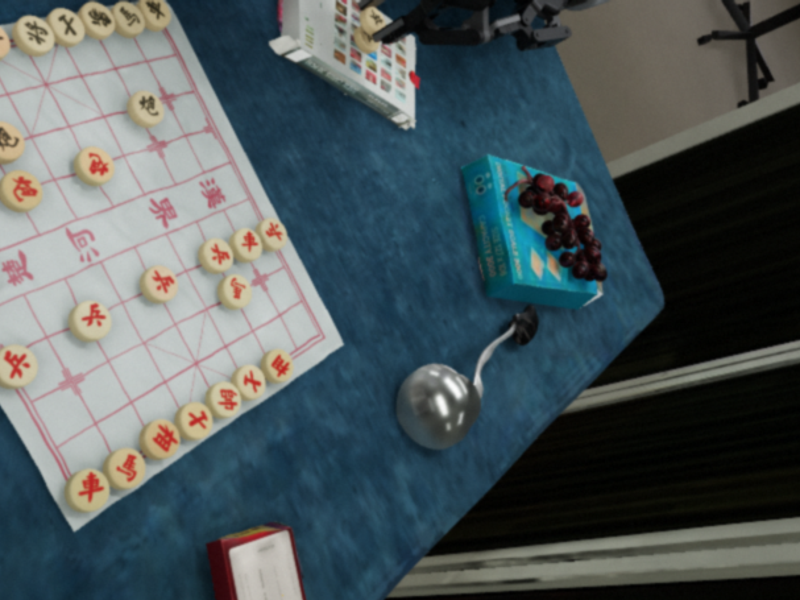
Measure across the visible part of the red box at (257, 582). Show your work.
Physical size ≈ 6.2 cm
Edges: (214, 590), (302, 575)
Apparent size = √((302 − 214)² + (590 − 575)²) = 89 px
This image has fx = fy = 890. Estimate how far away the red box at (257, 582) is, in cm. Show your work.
Depth = focal length × physical size / apparent size = 890 × 6.2 / 89 = 62.0 cm
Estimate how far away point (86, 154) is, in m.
0.58
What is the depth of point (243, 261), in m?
0.66
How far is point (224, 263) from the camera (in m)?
0.64
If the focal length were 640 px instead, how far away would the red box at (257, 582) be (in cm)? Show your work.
Depth = focal length × physical size / apparent size = 640 × 6.2 / 89 = 44.6 cm
